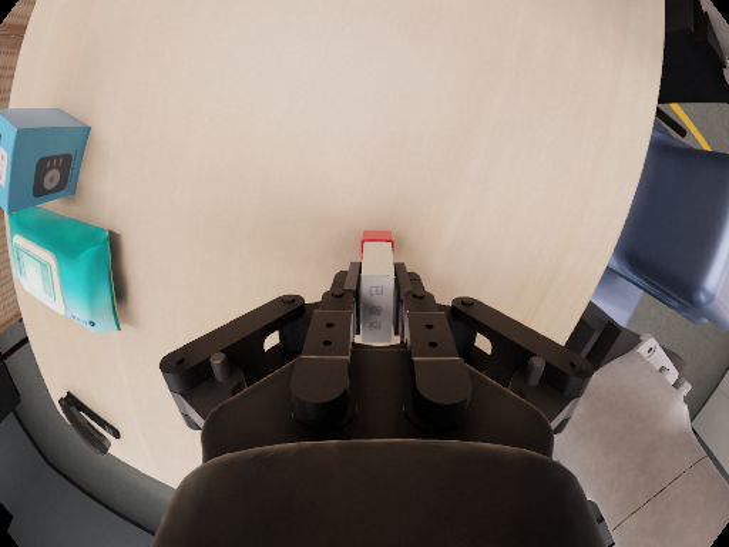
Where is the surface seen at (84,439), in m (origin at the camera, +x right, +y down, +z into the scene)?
(-0.431, 0.255, 0.274)

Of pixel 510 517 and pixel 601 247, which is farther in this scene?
pixel 601 247

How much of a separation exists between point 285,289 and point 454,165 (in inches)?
5.78

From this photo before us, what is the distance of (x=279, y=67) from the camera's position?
0.161 m

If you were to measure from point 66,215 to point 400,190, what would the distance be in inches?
12.67

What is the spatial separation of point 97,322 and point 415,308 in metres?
0.275

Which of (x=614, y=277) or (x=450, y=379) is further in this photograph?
(x=614, y=277)

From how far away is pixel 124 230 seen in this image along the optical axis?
0.668 ft

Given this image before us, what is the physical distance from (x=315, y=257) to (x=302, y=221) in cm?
2.6

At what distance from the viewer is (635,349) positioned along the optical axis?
8.24 inches

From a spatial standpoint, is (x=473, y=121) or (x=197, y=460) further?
(x=197, y=460)

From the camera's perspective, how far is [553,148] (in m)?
0.173

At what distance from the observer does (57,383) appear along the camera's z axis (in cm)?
30.3

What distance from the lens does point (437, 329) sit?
84 mm

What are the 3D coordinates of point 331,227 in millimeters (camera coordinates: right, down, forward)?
(-22, -31, 200)

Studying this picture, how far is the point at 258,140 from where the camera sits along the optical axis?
17.9 cm

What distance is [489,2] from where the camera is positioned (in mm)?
136
